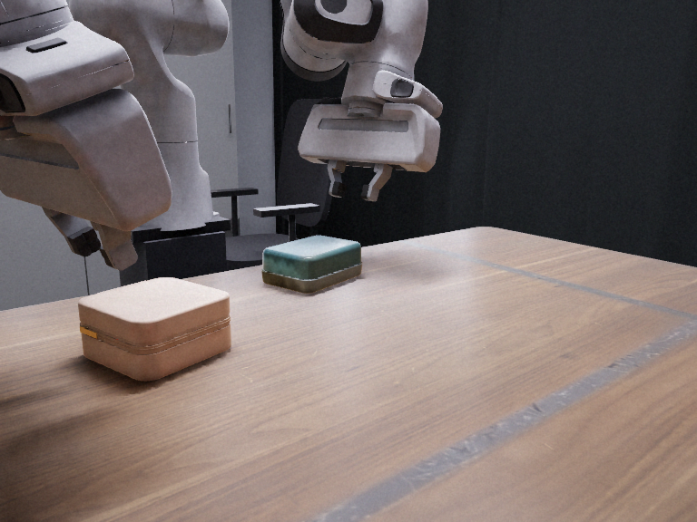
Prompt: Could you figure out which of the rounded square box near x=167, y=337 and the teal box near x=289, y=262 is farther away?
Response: In terms of distance to the camera, between the rounded square box near x=167, y=337 and the teal box near x=289, y=262 the larger belongs to the teal box.

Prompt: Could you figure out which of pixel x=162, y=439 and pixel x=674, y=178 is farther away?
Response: In terms of distance to the camera, between pixel x=162, y=439 and pixel x=674, y=178 the larger belongs to pixel x=674, y=178.

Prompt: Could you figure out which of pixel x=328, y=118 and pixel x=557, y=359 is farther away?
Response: In terms of distance to the camera, between pixel x=328, y=118 and pixel x=557, y=359 the larger belongs to pixel x=328, y=118.

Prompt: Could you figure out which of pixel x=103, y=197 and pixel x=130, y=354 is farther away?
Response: In terms of distance to the camera, between pixel x=103, y=197 and pixel x=130, y=354 the larger belongs to pixel x=130, y=354.

